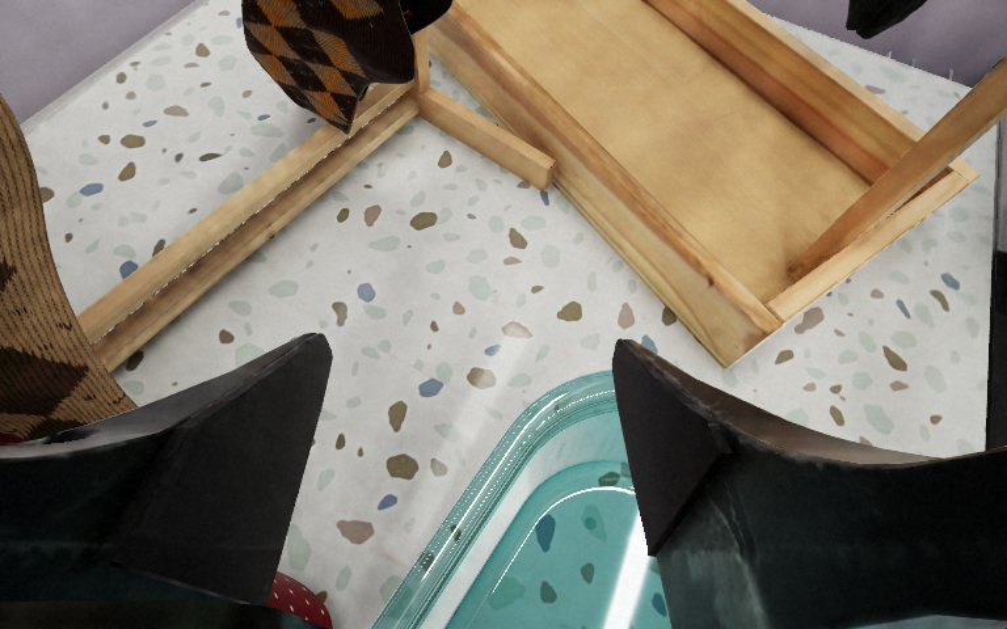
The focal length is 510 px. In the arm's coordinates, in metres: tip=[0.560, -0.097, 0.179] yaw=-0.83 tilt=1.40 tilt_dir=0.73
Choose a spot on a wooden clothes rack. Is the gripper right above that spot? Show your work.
Wooden clothes rack: at (451, 113)
Spot straight below the gripper: (464, 457)
Offset right in the picture ≈ -0.018 m
Offset up in the picture ≈ 0.256 m
Picture right, in the arm's axes = (cos(yaw), sin(yaw)) = (cos(-0.83), sin(-0.83)) = (0.675, -0.738)
Picture up, in the arm's axes = (-sin(yaw), cos(yaw)) = (0.738, 0.675)
Move = offset right × picture right + offset up × picture up = -0.018 × (0.675, -0.738) + 0.256 × (0.738, 0.675) = (0.177, 0.186) m
Target = tip + move = (0.560, -0.097) + (0.177, 0.186) = (0.737, 0.089) m
Length of the move = √(0.177² + 0.186²) = 0.257 m
Lined up (within 0.02 m)? 0.257 ≥ 0.02, so no
